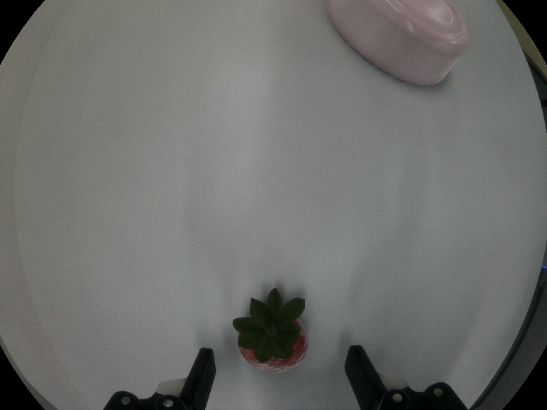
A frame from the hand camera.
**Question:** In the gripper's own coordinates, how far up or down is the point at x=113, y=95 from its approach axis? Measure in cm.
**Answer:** You'd move 17.2 cm up.

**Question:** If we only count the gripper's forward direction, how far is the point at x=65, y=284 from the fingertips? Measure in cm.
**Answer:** Approximately 2.1 cm.

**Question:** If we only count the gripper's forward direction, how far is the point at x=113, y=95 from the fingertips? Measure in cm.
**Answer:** Approximately 2.2 cm.

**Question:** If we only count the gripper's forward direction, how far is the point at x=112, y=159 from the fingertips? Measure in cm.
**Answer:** Approximately 2.2 cm.

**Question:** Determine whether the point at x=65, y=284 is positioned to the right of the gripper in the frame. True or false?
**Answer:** False.

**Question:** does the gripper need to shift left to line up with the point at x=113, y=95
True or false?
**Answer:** True.

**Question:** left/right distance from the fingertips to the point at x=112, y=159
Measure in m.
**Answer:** Something like 0.119 m left.

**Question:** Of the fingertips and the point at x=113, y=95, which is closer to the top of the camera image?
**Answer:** The point at x=113, y=95 is nearer the top of the camera image than the fingertips.

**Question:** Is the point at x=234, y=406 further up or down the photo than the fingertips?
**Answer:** The point at x=234, y=406 is further down in the photo.

